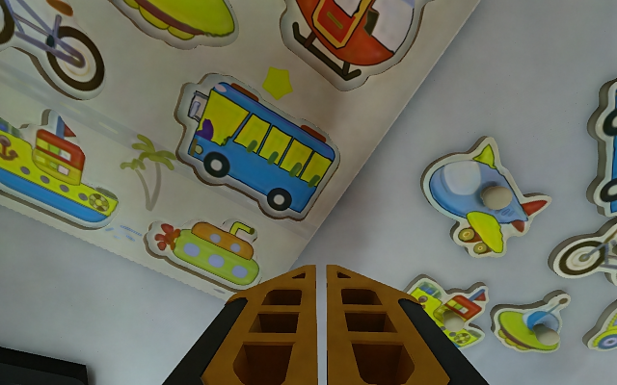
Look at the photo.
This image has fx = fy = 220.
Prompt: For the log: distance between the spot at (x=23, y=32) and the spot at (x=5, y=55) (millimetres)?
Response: around 13 millimetres

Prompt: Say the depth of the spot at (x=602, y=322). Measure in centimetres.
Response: around 15.4 centimetres

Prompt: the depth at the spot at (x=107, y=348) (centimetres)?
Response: around 18.5 centimetres

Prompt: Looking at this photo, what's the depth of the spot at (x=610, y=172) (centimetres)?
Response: around 11.3 centimetres

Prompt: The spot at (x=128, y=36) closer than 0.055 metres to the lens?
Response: no

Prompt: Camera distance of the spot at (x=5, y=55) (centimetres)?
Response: around 9.8 centimetres

